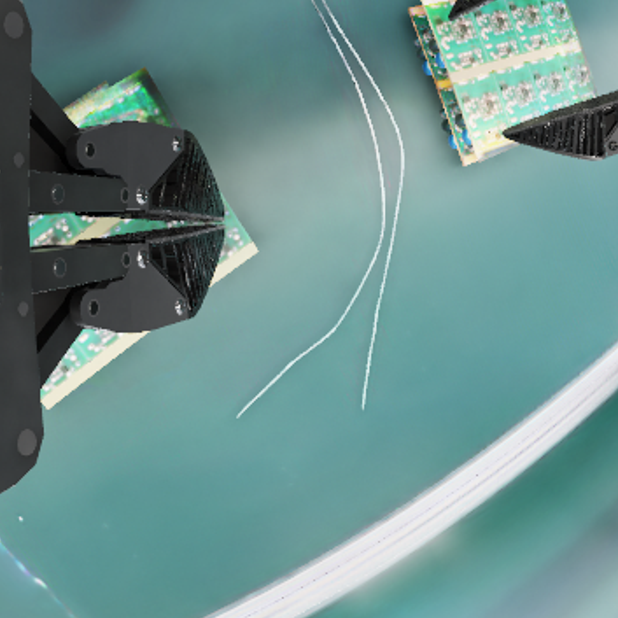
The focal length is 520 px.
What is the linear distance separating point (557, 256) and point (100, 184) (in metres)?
0.311

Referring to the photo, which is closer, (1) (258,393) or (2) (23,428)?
(2) (23,428)

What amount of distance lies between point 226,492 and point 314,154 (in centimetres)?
19.0

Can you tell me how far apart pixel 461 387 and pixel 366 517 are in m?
0.103

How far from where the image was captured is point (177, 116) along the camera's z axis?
0.235m

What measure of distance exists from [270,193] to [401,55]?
0.113 metres

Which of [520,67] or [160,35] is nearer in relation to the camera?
[160,35]

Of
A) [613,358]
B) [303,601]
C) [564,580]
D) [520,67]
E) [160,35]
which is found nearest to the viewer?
[160,35]

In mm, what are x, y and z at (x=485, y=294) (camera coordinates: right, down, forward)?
(111, -8, 312)

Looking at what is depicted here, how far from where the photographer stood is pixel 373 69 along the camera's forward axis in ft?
0.865

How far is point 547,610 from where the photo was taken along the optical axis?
1.308 ft

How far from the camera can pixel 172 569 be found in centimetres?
27.1

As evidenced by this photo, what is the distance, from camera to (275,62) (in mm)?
246

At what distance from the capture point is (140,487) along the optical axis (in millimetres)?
259

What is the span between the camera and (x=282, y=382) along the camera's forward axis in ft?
0.906

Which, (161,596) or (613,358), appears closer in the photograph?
(161,596)

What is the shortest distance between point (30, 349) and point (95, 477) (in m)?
0.202

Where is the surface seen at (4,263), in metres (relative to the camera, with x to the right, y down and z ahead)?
(-0.048, -0.006, 0.072)

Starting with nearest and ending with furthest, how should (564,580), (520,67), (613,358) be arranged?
(520,67)
(613,358)
(564,580)

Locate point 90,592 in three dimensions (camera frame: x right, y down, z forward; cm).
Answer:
(-13.3, 16.8, 25.7)

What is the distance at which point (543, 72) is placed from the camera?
0.269 metres

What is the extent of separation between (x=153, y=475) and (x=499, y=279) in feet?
0.785

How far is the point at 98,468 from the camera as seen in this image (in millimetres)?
250
